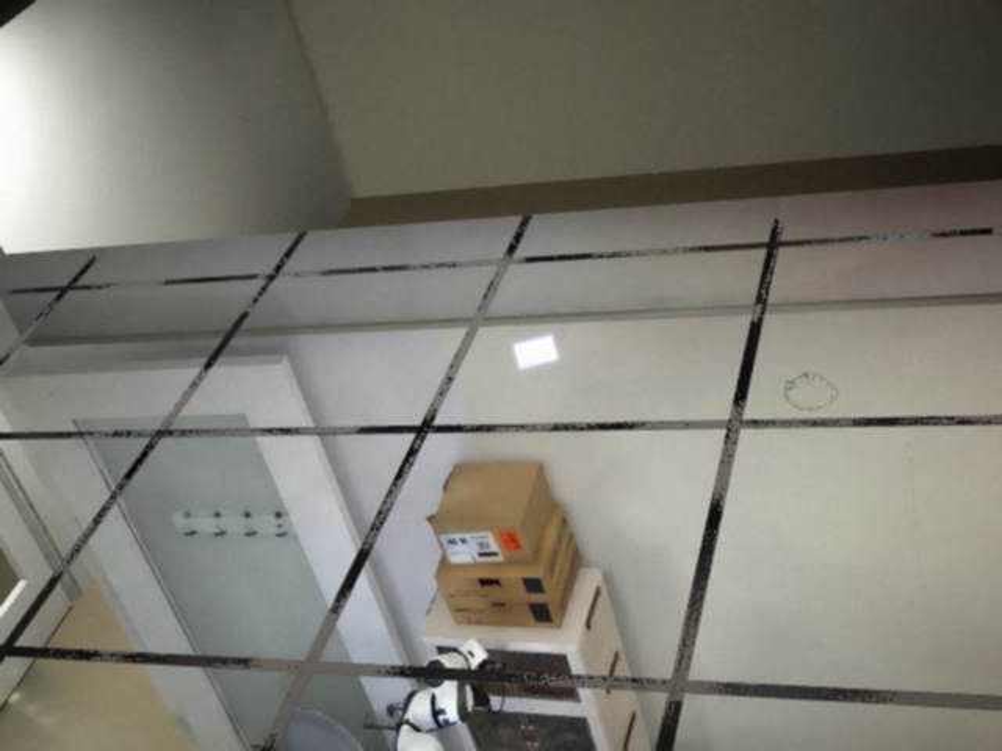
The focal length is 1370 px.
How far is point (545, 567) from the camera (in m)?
3.638
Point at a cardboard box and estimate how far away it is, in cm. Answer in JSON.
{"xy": [478, 529], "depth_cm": 360.9}
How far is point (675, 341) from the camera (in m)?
3.380
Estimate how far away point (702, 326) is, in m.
3.329
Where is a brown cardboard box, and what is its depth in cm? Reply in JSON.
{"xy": [534, 590], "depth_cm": 365.7}
